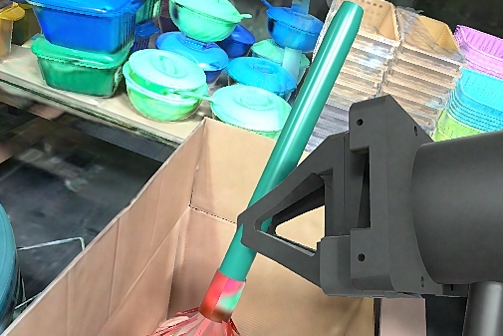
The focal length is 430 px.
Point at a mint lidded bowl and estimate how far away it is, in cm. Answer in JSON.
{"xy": [240, 110], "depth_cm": 94.7}
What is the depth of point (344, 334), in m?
1.040
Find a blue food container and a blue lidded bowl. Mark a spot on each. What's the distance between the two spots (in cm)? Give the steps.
Blue food container: pixel (116, 40), depth ≈ 94.4 cm
Blue lidded bowl: pixel (270, 80), depth ≈ 109.5 cm
Gap in the image plane ≈ 33.7 cm
Depth gap = 109.5 − 94.4 = 15.1 cm
Total distance = √(gap in the image plane² + depth gap²) = √(33.7² + 15.1²) = 36.9 cm
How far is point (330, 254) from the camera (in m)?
0.146
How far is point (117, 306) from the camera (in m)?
0.689
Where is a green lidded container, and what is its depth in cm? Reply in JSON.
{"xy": [94, 59], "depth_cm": 92.7}
